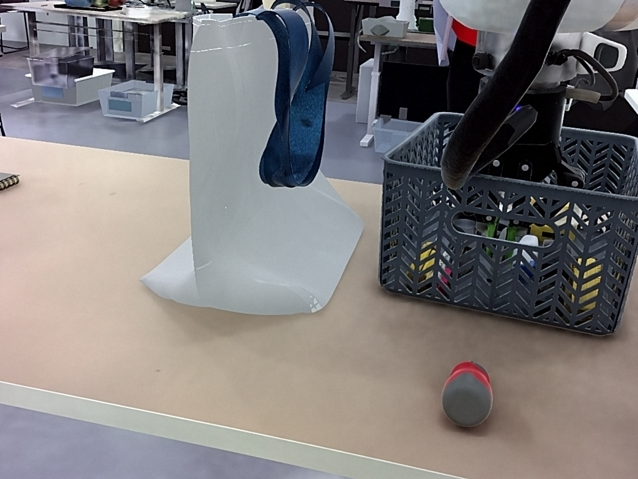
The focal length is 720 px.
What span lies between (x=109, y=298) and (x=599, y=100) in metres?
0.46

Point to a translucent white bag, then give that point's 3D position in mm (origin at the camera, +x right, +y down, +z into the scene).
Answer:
(257,160), at (-60, -77, 701)

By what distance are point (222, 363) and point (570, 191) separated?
306mm

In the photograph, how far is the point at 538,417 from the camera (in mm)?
502

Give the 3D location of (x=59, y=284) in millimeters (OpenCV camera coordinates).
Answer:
(-234, 41, 650)

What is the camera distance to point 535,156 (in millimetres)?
647

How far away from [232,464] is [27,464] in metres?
0.49

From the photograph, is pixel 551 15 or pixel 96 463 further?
pixel 96 463

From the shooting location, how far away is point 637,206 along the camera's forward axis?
56.7cm

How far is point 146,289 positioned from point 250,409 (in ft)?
0.69

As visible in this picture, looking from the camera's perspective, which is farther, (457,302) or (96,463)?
(96,463)

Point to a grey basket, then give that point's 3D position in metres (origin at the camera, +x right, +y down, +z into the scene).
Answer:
(416, 211), at (0.085, -0.024, 0.631)

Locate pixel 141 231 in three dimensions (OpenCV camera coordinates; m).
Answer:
(-0.193, -0.008, 0.785)

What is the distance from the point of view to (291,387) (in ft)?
1.70

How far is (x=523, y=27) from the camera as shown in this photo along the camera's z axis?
423 millimetres

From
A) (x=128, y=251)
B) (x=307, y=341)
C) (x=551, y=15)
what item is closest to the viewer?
(x=551, y=15)

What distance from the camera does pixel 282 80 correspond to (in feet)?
2.02

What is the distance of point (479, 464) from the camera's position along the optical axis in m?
0.45

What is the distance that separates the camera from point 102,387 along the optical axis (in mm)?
502
